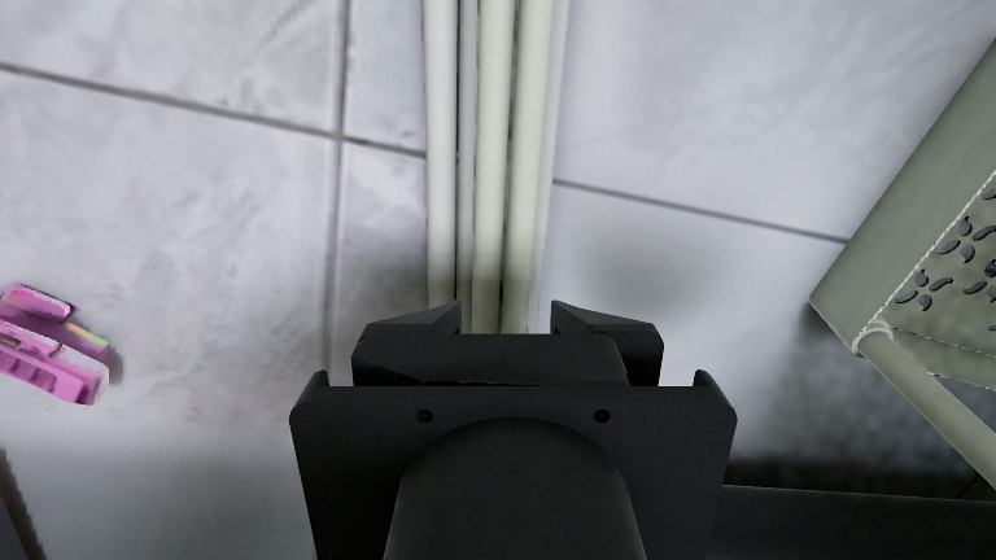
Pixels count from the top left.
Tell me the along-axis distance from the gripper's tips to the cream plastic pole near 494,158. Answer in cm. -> ~5.1 cm
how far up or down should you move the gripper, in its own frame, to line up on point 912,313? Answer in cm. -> down by 4.6 cm
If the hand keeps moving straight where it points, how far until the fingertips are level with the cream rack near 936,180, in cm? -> ~5.4 cm
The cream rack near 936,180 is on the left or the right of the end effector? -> right
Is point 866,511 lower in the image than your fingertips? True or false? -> true
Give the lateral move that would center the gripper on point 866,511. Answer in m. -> right by 0.225 m
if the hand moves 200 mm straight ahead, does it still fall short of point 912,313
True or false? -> false
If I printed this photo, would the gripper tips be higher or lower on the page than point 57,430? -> higher
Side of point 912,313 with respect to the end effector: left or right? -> right
